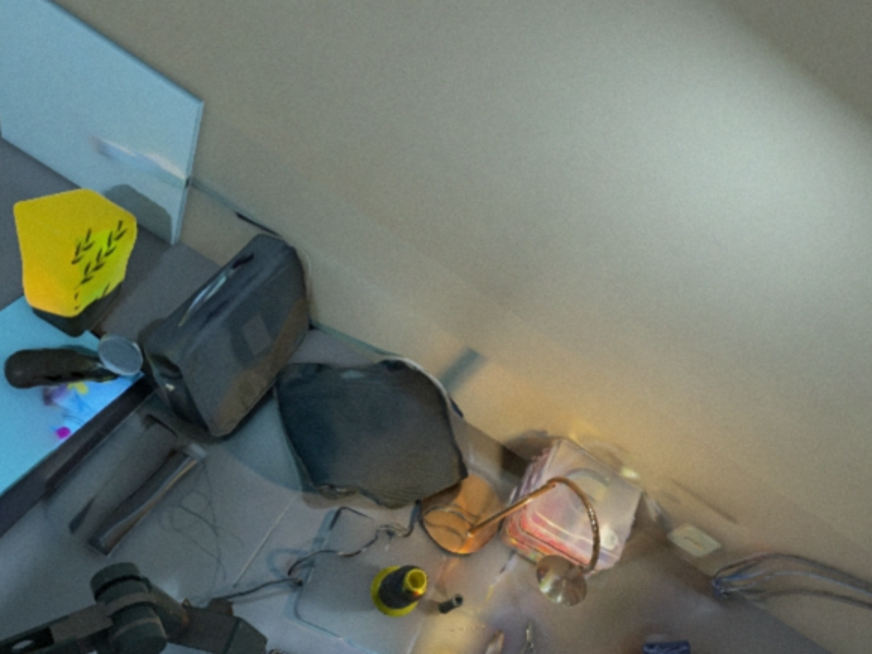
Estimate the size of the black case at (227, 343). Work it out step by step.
Actual size ≈ 27.6 cm
Edge pixels: (168, 403), (308, 263)
Size in the image = √((308 - 168)² + (403 - 263)²) = 198 px
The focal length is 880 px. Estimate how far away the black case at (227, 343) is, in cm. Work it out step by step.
Distance from the camera = focal length × actual size / size in the image = 880 × 27.6 / 198 = 122.7 cm
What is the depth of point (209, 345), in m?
1.164
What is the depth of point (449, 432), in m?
1.386
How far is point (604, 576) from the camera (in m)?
1.476
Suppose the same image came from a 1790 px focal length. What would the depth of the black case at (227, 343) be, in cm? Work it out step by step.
Distance from the camera = focal length × actual size / size in the image = 1790 × 27.6 / 198 = 249.5 cm
